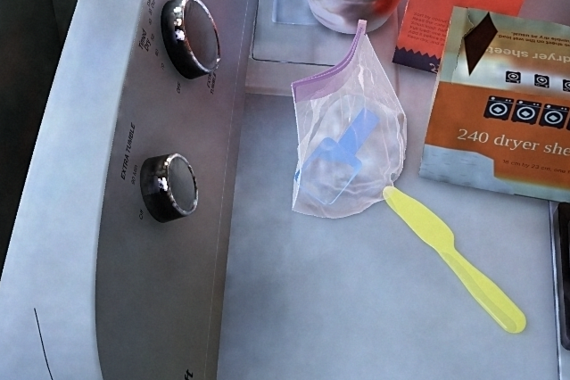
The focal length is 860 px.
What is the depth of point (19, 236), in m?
0.561
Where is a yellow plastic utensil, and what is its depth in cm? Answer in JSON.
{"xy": [480, 284], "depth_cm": 72.9}
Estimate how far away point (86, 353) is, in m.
0.526
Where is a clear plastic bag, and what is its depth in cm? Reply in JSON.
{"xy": [366, 149], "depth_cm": 73.0}
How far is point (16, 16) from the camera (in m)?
1.180
